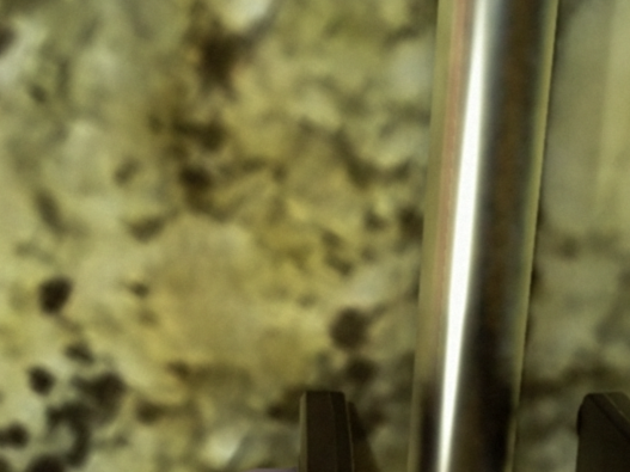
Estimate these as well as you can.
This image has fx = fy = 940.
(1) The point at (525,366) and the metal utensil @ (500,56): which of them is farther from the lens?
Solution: point at (525,366)
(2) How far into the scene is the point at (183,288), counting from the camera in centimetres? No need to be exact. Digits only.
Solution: 16
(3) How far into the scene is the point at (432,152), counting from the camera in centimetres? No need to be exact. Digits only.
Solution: 15
